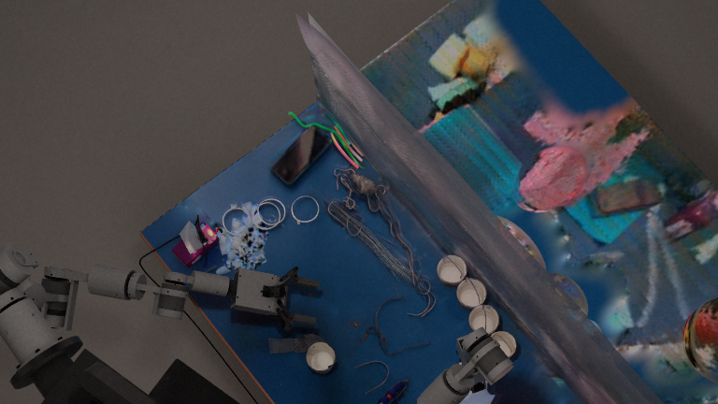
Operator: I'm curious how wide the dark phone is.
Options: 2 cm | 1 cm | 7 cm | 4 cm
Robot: 7 cm
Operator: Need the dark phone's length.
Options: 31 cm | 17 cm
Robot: 17 cm
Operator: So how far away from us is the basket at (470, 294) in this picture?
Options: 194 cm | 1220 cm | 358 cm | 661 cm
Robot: 358 cm
